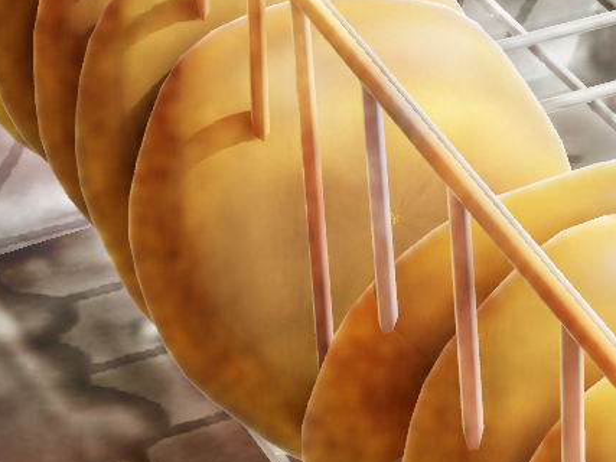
farthest of point x=338, y=295 and point x=149, y=417: point x=149, y=417
farthest of point x=188, y=363 and point x=559, y=64: point x=559, y=64
farthest of point x=90, y=253 and point x=328, y=456: point x=90, y=253
estimated 3D distance, point x=338, y=295 to point x=188, y=363 (centimeters): 3.0
distance from camera to point x=466, y=186 (centimeters): 37.7
point x=559, y=64 distance from point x=466, y=186 (centimeters): 24.3
